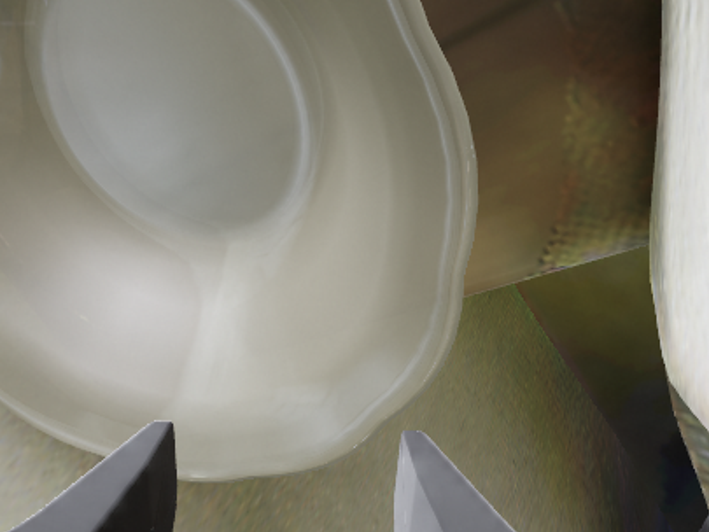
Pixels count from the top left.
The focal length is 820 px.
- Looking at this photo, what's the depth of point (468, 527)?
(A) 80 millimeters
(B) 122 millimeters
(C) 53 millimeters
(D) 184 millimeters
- A
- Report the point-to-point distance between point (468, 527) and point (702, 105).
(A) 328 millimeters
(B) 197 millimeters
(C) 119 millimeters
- C
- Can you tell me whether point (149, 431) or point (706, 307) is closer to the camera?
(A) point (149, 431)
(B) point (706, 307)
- A
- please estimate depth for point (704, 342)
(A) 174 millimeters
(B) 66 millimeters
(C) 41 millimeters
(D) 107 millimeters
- A
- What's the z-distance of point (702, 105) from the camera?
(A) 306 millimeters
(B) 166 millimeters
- B
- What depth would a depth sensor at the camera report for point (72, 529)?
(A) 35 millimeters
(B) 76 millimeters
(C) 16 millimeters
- B
